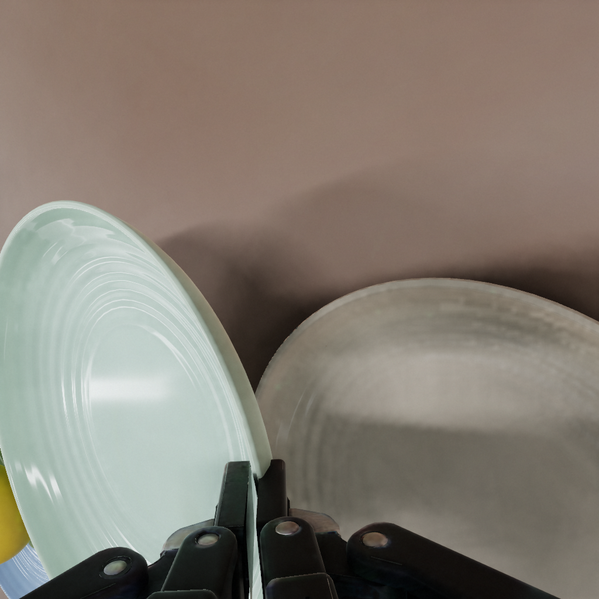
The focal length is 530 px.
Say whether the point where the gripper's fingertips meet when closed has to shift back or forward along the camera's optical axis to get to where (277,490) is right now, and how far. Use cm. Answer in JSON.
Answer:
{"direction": "back", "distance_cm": 2.1}

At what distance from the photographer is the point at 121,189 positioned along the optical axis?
32.7cm

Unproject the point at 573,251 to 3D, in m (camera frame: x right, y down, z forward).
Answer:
(0.089, -0.016, 0.172)

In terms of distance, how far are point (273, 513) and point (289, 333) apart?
134 millimetres

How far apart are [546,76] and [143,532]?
246 millimetres

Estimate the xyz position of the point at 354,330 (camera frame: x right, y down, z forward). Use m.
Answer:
(0.022, 0.013, 0.213)

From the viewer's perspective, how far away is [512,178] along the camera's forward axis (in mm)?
181

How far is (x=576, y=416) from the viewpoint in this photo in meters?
0.17

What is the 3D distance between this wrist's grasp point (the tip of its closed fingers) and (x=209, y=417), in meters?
0.05

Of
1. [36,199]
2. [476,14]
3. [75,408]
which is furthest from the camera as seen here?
[36,199]

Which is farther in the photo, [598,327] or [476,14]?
[476,14]

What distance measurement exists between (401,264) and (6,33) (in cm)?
36.0

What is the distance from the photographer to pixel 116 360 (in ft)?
0.78

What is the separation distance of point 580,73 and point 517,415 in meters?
0.11

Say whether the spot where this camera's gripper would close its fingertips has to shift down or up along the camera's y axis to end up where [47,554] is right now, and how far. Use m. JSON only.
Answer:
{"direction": "down", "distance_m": 0.068}

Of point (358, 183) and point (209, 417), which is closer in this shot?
point (209, 417)

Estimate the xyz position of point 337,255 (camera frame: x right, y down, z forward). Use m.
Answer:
(0.016, -0.019, 0.231)

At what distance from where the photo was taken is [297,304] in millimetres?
250

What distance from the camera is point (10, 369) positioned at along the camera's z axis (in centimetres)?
27.2

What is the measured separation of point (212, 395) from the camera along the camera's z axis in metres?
0.20

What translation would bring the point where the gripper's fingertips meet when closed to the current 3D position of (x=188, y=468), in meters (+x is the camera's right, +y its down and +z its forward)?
(-0.034, 0.008, 0.054)

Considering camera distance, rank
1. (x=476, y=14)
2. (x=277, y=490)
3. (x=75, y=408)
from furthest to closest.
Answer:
(x=75, y=408) → (x=476, y=14) → (x=277, y=490)

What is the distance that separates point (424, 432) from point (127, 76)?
253 mm

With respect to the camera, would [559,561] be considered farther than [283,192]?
No

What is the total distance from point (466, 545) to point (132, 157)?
266 millimetres

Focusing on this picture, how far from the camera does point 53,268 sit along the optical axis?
0.24m

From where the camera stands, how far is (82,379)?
261 mm
